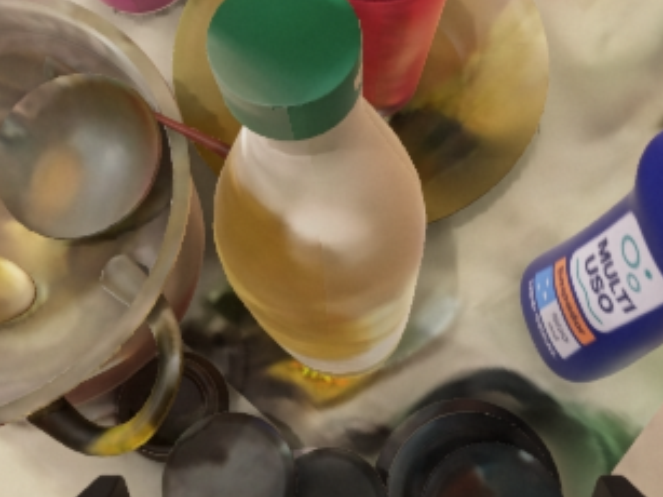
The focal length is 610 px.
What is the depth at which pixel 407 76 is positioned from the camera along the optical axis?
0.35 meters

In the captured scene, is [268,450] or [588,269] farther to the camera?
[268,450]

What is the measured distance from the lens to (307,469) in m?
0.32

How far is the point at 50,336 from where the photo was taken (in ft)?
0.96

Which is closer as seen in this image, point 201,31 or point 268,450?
point 268,450

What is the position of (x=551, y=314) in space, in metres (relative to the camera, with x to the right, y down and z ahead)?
(0.117, 0.035, 0.314)

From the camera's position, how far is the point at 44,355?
0.956 ft

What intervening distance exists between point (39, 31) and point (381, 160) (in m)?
0.26

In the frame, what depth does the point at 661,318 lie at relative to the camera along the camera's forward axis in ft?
0.76

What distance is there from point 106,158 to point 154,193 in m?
0.03

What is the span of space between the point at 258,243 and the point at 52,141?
0.19 m

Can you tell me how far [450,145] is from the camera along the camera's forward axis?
392 millimetres

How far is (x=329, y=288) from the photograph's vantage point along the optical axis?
0.18m

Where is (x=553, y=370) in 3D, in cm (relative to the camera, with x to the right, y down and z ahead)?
(13.0, 7.2, 34.3)

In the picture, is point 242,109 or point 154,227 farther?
point 154,227

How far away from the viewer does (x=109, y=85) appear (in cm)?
30.1

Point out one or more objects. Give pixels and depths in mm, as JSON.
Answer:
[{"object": "large dark disc", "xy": [480, 489], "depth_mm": 308}, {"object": "small dark disc", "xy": [240, 461], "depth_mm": 320}, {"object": "ladle", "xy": [104, 150], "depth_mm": 311}, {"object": "yellow bottle", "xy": [303, 245], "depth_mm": 170}]

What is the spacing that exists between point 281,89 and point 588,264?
0.639 ft
